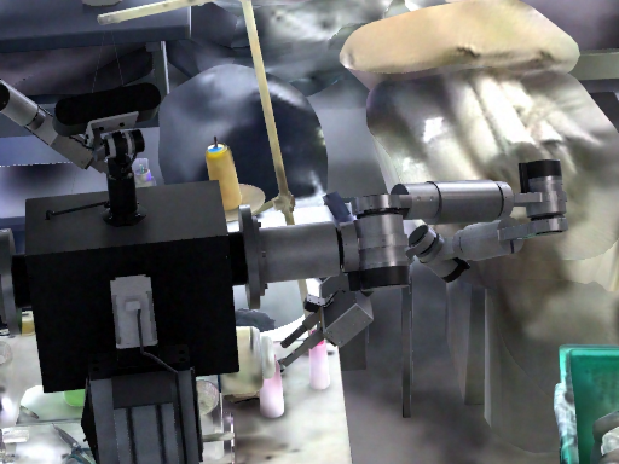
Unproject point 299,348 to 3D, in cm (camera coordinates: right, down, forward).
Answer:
(-1.7, 19.8, 331.1)

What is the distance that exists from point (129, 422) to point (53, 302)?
0.745 feet

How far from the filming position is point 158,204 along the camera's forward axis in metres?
2.844

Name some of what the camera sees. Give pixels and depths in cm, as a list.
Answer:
- thread stand (284,202): 342.8 cm
- pale pink cylinder (317,382): 345.5 cm
- teal handled scissors (74,445): 333.0 cm

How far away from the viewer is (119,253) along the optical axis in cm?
274.2

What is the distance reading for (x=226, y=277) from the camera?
109.48 inches

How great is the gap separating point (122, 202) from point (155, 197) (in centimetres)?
9.0

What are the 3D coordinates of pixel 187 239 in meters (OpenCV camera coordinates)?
(-0.171, 0.011, 2.746)

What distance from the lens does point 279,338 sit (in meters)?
3.637

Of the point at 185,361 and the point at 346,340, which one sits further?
the point at 346,340

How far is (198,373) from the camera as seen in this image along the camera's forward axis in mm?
2849

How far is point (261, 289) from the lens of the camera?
284.1 centimetres

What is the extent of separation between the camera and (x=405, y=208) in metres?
2.900

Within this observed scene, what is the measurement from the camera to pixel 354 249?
2850 millimetres

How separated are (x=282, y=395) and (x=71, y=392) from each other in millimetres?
375

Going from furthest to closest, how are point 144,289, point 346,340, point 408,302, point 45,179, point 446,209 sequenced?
point 45,179 > point 408,302 > point 346,340 > point 446,209 > point 144,289

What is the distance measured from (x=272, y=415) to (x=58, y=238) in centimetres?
75.1

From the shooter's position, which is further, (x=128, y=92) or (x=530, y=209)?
(x=530, y=209)
